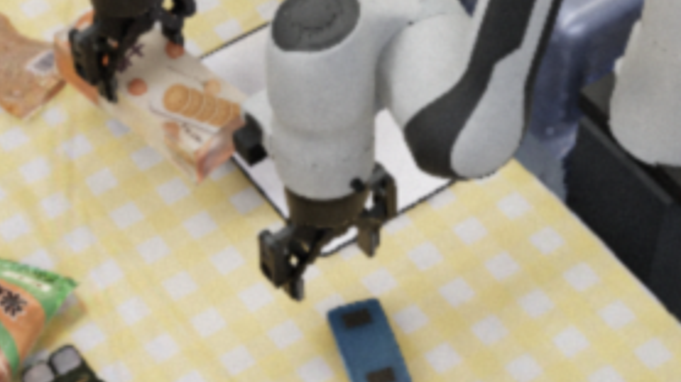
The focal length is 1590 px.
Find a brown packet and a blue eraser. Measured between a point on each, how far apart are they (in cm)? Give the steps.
Brown packet: at (13, 62), depth ≈ 174.1 cm
Blue eraser: at (358, 339), depth ≈ 151.4 cm
Offset in the image plane ≈ 48.0 cm
Depth offset = 174.1 - 151.4 = 22.7 cm
Distance = √(offset in the image plane² + depth offset²) = √(48.0² + 22.7²) = 53.1 cm
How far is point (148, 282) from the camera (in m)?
1.59
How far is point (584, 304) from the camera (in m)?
1.55
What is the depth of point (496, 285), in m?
1.57
